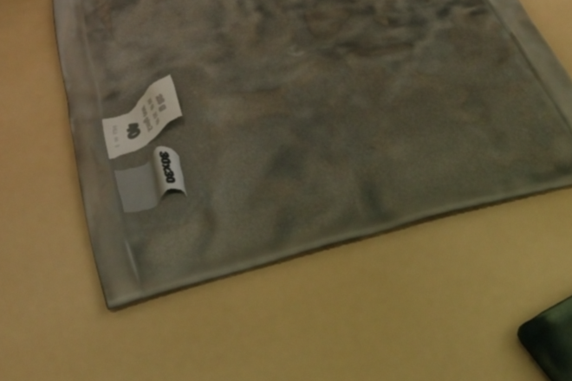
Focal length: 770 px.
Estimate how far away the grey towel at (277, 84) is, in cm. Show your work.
Physical span ≈ 30.6 cm
Edges: (72, 139), (530, 17)
Span in the image = √((530 - 72)² + (139 - 17)²) = 474 px
Distance from the camera = focal length × physical span / span in the image = 770 × 30.6 / 474 = 49.7 cm
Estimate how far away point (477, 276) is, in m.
0.407
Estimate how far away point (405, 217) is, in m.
0.424
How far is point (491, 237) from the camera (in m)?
0.421
